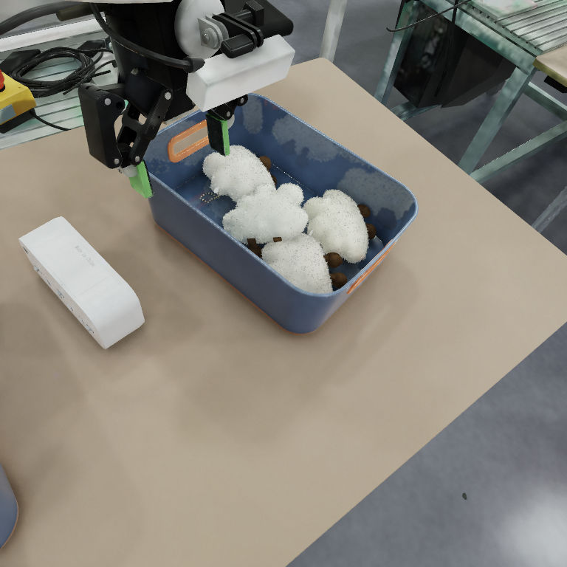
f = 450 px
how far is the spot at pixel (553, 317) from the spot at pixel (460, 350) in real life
~143 millimeters
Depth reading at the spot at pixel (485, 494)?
~1290 millimeters
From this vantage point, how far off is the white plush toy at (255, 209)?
~512 millimeters
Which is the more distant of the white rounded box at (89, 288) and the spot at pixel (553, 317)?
the spot at pixel (553, 317)
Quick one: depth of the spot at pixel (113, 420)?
~421 millimeters
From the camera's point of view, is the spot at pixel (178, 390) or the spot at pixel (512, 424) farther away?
the spot at pixel (512, 424)
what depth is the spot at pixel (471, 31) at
~1451 millimeters
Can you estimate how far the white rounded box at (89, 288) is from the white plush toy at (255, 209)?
~197 millimeters
